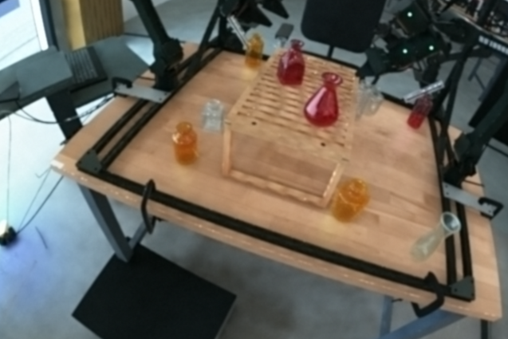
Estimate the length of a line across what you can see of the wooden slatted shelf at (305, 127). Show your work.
Physical span: about 25.0 cm
Edge pixels: (234, 105), (352, 142)
Span in the image = sqrt((352 - 234)^2 + (142 - 105)^2) = 124 px
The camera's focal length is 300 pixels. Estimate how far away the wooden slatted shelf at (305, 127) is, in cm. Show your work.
Depth = focal length * physical span / span in the image = 300 * 25.0 / 124 = 60.5 cm
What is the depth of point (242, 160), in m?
0.73
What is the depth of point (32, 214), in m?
1.27
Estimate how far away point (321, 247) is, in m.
0.59
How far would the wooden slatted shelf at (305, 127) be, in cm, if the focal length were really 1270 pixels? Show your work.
Depth = focal length * physical span / span in the image = 1270 * 25.0 / 124 = 256.0 cm
